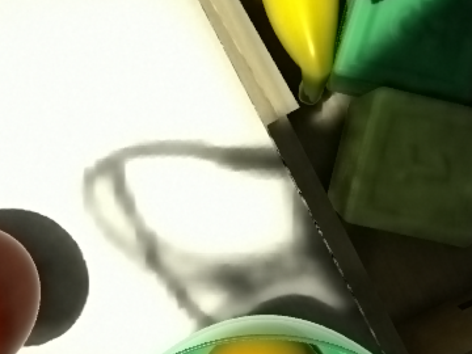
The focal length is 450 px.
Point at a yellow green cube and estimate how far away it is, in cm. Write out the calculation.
Pixel: (442, 189)
Edges: (401, 234), (434, 98)
Size in the image = √((434 - 401)² + (234 - 98)²) = 140 px
True size ≈ 5.3 cm
Depth = focal length × true size / size in the image = 450 × 5.3 / 140 = 17.0 cm
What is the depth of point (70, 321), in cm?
24.9
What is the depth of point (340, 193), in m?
0.199
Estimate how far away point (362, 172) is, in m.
0.174
